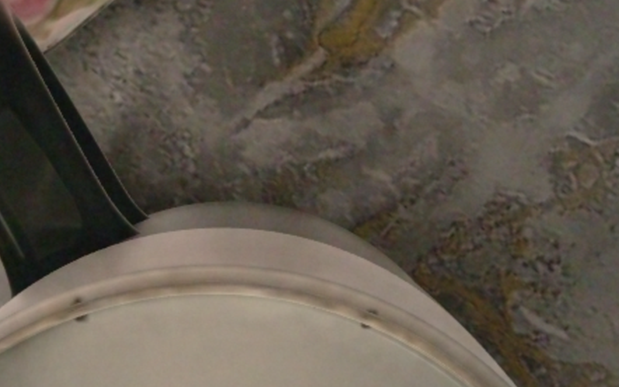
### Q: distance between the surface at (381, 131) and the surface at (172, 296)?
4 inches.

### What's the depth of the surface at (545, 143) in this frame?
7 inches.

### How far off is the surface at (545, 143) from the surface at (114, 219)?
4 inches.

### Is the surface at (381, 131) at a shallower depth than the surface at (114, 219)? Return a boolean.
False

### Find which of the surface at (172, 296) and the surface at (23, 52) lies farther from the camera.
The surface at (23, 52).

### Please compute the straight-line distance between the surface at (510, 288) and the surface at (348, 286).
4 inches.

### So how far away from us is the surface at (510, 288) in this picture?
7 inches.

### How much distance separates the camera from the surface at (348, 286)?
3 inches.

